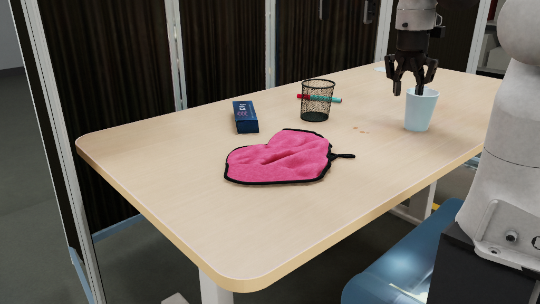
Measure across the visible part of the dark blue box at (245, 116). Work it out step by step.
Physical size ≈ 5.7 cm
Endpoints: (235, 118), (256, 115)
Size in the image = √((256 - 235)² + (118 - 115)²) = 21 px
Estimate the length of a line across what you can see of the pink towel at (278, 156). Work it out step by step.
Physical size ≈ 24.3 cm
Endpoints: (226, 159), (334, 153)
Size in the image = √((334 - 226)² + (159 - 153)²) = 108 px
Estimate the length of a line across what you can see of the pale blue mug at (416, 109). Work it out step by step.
Physical size ≈ 12.3 cm
Endpoints: (410, 130), (425, 86)
Size in the image = √((425 - 410)² + (130 - 86)²) = 46 px
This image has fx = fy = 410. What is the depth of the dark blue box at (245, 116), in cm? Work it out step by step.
Depth = focal length · physical size / size in the image = 410 · 5.7 / 21 = 111.3 cm
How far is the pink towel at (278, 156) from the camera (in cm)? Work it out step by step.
Depth = focal length · physical size / size in the image = 410 · 24.3 / 108 = 92.2 cm
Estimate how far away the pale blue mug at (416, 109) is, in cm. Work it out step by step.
Depth = focal length · physical size / size in the image = 410 · 12.3 / 46 = 109.6 cm
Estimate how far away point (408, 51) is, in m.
1.003
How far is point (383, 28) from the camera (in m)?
1.837
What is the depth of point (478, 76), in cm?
155.4
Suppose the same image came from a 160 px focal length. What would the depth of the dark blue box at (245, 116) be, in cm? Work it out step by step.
Depth = focal length · physical size / size in the image = 160 · 5.7 / 21 = 43.4 cm
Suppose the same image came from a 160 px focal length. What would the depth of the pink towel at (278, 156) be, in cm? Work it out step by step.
Depth = focal length · physical size / size in the image = 160 · 24.3 / 108 = 36.0 cm
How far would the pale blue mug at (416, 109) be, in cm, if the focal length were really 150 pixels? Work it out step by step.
Depth = focal length · physical size / size in the image = 150 · 12.3 / 46 = 40.1 cm
